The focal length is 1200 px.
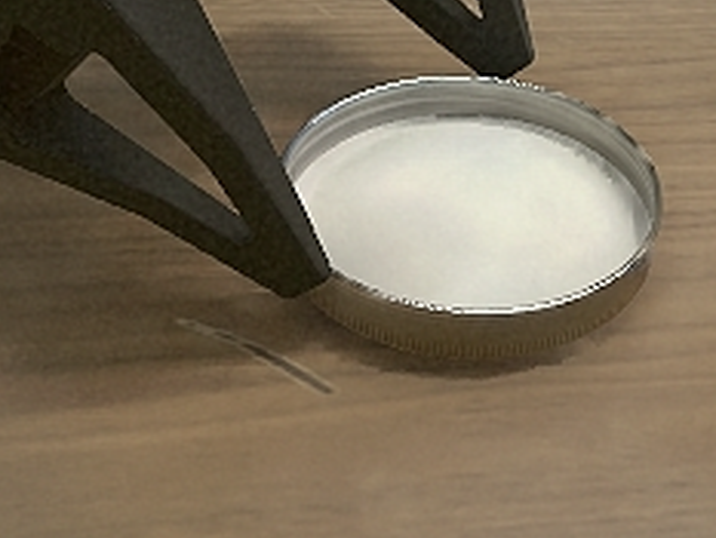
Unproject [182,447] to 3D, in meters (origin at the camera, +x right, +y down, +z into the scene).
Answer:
(-0.032, 0.033, 0.223)

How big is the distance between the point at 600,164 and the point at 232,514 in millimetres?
126

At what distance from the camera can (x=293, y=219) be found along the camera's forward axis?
22.7 cm

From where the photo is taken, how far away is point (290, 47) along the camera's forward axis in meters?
0.33

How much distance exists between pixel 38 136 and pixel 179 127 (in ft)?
0.11

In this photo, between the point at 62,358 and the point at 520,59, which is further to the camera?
the point at 520,59

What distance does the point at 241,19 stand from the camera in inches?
13.49

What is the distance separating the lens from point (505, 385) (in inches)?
9.14

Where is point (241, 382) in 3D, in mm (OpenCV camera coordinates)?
(-22, 22, 235)

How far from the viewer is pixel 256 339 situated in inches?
9.61

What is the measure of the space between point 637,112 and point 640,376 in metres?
0.10

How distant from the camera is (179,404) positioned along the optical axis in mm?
231

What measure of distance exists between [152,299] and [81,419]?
0.03 metres

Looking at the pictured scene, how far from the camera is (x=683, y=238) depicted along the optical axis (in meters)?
0.27

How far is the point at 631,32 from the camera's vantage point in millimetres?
336
